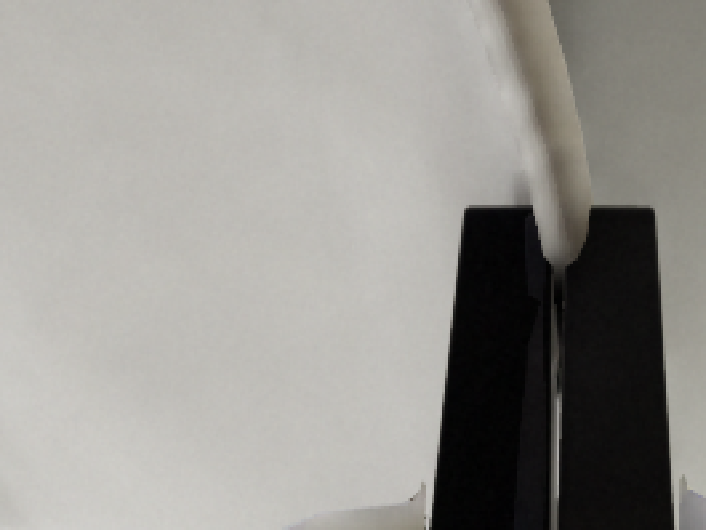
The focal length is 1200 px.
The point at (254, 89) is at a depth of 0.110m.
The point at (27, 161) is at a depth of 0.130m.
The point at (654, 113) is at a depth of 0.153m.
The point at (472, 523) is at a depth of 0.073m.
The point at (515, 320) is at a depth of 0.084m.
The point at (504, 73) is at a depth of 0.077m.
